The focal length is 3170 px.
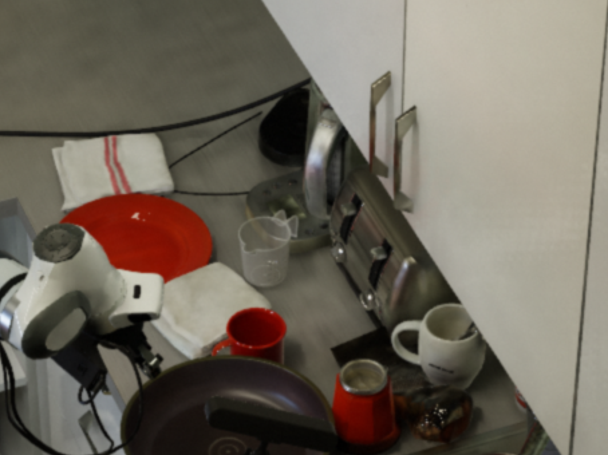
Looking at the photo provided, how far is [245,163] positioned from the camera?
5.207 meters

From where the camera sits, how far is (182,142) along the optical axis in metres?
5.249

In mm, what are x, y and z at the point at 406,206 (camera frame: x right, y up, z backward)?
(138, 28, -4285)

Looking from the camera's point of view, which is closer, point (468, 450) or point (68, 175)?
point (468, 450)

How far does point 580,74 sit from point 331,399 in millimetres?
1264

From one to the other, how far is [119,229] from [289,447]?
571 millimetres

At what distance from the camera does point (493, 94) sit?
12.798ft

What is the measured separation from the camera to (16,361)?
5.458m

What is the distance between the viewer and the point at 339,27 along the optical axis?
4.399 meters

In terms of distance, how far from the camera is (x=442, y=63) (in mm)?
4046

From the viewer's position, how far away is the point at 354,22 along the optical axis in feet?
14.213

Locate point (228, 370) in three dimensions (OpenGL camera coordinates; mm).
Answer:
(-114, -214, -4770)

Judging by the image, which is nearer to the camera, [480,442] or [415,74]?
[415,74]

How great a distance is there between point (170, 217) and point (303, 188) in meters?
0.218

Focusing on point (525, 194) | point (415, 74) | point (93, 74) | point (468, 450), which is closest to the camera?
point (525, 194)

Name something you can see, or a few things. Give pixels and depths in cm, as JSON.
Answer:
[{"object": "cabinet door", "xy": [482, 189], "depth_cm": 401.8}, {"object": "red mug", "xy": [257, 341], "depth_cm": 485.4}]

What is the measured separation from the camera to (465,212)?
4.099 metres

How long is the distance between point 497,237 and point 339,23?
0.524 m
